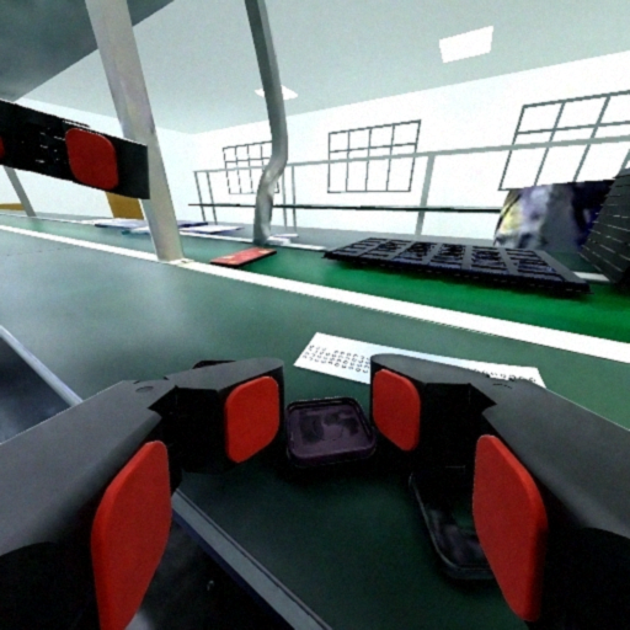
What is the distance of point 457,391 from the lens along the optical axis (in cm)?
10.2

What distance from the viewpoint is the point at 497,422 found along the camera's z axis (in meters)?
0.070

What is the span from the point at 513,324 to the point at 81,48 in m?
1.614

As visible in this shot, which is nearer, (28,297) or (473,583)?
(473,583)

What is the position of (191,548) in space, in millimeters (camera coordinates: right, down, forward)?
(-185, 350, 360)

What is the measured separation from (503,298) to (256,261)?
0.500 m

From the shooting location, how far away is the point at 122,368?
0.707ft

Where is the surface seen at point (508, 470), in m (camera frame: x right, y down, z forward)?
(0.047, 0.038, 0.058)

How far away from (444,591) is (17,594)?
0.129 m

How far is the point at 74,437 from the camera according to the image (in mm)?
63

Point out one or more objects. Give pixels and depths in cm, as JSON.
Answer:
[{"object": "black tray", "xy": [363, 255], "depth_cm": 56.5}, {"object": "red rectangular slab", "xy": [235, 262], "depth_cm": 53.6}]

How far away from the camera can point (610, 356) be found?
0.741 feet

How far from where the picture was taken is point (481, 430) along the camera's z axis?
0.076 m

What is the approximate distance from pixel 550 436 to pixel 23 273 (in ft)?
2.568

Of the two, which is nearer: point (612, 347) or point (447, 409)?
point (447, 409)

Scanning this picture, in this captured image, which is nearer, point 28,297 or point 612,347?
point 612,347

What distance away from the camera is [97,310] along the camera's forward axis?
32.6cm

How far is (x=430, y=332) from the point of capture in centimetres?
27.0
